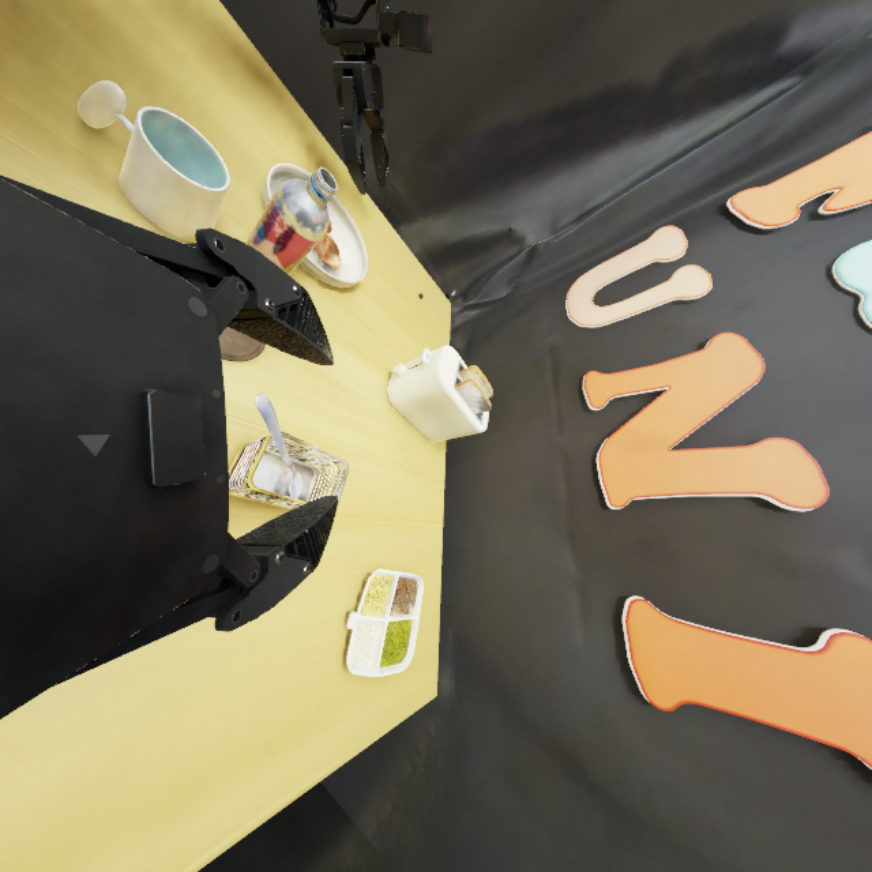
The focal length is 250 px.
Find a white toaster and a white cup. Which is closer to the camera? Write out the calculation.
White toaster: pixel (443, 414), depth ~ 59.6 cm
White cup: pixel (176, 158), depth ~ 31.8 cm
Comparison: 31.8 < 59.6
Answer: white cup
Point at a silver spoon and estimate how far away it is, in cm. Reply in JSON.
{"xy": [262, 408], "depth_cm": 25.9}
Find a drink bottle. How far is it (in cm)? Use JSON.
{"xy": [299, 209], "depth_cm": 32.4}
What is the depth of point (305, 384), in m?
0.45
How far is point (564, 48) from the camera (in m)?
0.82
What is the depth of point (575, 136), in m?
0.93
